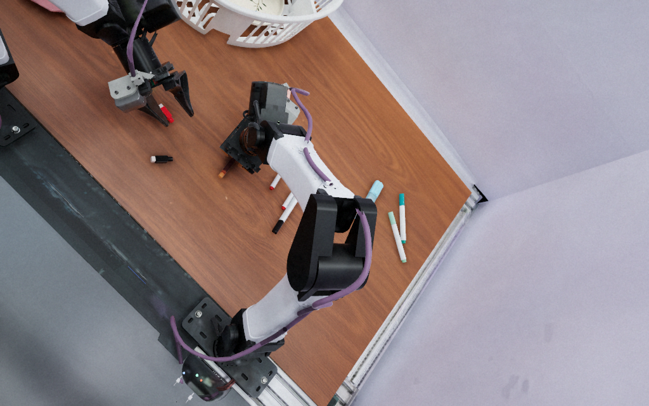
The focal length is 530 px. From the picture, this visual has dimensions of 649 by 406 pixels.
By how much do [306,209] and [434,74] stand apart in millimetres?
781

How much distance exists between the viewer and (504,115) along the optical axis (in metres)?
1.265

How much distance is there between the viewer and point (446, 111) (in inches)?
53.47

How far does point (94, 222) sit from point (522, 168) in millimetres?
998

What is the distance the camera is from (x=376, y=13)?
1288 millimetres

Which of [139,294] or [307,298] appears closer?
[307,298]

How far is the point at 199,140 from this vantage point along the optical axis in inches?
41.79

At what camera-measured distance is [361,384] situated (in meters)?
1.164

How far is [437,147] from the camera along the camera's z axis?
141.9cm

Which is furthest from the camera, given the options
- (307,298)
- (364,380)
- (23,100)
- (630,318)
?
(364,380)

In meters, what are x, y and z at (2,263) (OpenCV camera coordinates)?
(-0.508, 0.096, 0.833)

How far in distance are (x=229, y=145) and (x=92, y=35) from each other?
0.968ft

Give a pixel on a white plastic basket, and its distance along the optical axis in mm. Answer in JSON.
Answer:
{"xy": [231, 18], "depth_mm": 1040}

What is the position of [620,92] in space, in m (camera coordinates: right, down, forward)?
(0.598, -0.224, 1.066)

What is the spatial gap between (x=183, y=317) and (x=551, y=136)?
2.961ft

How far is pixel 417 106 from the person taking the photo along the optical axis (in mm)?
1399

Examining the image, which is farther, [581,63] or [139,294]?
[581,63]

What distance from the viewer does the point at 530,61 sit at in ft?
3.733
